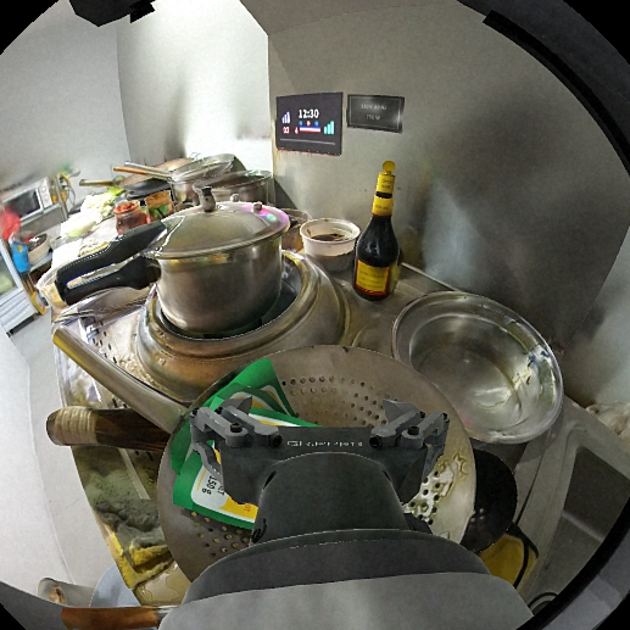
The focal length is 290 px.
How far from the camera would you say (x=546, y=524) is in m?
0.200

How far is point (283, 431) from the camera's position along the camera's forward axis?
0.128m

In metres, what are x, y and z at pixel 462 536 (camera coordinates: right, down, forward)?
(0.114, 0.166, 0.149)

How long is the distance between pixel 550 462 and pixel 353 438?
371mm

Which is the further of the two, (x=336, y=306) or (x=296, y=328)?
(x=336, y=306)

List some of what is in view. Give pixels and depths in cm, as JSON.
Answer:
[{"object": "dark sauce bottle", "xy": [371, 244], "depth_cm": 53.1}]

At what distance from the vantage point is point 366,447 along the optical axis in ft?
0.370

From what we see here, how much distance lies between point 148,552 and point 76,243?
3.960 ft

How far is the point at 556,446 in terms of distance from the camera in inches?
11.07

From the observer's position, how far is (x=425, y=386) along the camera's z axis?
27.9 centimetres

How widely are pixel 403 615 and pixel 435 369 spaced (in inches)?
19.30

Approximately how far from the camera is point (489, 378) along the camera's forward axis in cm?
44.1

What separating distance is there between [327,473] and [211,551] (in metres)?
0.227

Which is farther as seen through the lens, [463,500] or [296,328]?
[296,328]

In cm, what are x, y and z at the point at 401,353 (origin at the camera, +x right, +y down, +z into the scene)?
(13.0, 5.8, 41.3)

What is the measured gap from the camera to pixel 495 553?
0.613ft

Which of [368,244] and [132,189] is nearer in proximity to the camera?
[368,244]

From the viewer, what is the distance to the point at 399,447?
112 mm
